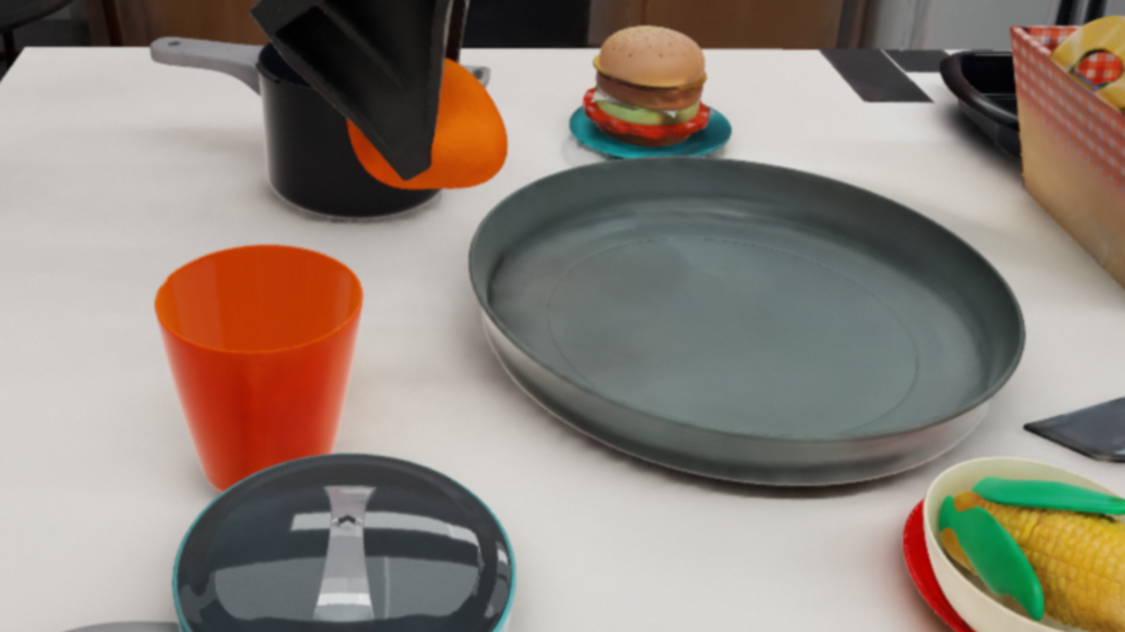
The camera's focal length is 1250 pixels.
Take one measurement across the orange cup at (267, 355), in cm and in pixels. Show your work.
Physical size ~ 7.2 cm
Edges: (173, 385), (359, 328)
Apparent size = sqrt((359 - 173)**2 + (385 - 328)**2) = 195 px
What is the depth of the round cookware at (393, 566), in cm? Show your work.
Physical size ~ 11.1 cm
Edges: (177, 566), (511, 566)
Apparent size = 511 - 177 = 334 px
Depth = focal length * physical size / apparent size = 1250 * 11.1 / 334 = 41.5 cm
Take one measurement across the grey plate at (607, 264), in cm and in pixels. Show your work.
Physical size ~ 24.3 cm
Edges: (468, 266), (1012, 375)
Apparent size = sqrt((1012 - 468)**2 + (375 - 266)**2) = 555 px
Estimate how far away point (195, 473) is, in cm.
50.1
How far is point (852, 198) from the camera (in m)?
0.665
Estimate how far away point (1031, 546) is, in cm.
40.7
